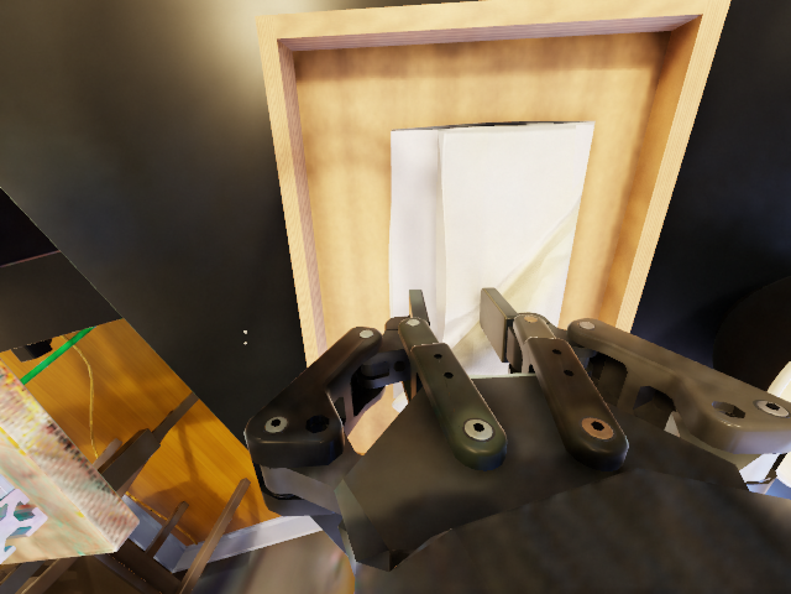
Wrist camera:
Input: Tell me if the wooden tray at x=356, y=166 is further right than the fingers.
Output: Nope.
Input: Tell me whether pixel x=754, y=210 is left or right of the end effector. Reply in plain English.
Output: The lateral correction needed for pixel x=754, y=210 is to the right.
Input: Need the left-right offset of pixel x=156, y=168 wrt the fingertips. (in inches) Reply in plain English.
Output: Compared with the fingertips, pixel x=156, y=168 sits off to the side by 7 in to the left.
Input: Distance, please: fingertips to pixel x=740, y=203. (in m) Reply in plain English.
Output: From the fingertips, the distance to pixel x=740, y=203 comes to 0.16 m.
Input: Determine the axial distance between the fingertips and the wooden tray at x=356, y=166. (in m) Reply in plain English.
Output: Along the gripper's pointing direction, the wooden tray at x=356, y=166 lies ahead of the fingertips by 0.03 m.
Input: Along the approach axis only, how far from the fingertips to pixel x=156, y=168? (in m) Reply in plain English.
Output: The along-axis distance from the fingertips to pixel x=156, y=168 works out to 0.05 m.
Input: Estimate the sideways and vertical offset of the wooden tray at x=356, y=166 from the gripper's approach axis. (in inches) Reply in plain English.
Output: In gripper coordinates, pointing the fingers straight at the wooden tray at x=356, y=166 calls for a shift of 2 in to the left and 3 in up.
